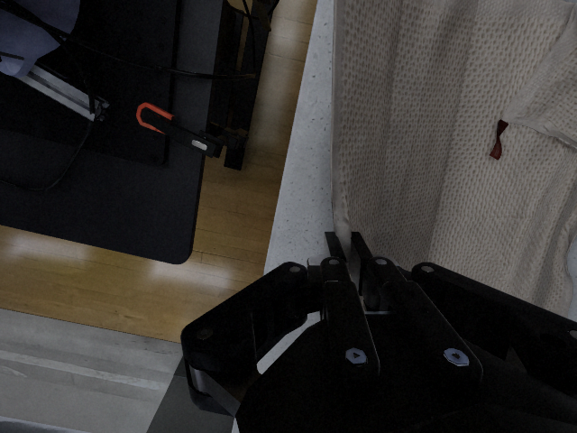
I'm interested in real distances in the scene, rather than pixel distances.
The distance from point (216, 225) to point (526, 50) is 45.5 inches.
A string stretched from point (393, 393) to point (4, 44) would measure 15.7 inches.
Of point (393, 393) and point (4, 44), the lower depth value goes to point (393, 393).
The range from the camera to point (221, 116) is 41.0 inches.
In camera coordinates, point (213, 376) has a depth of 3.1 inches.
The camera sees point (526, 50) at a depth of 9.2 inches.
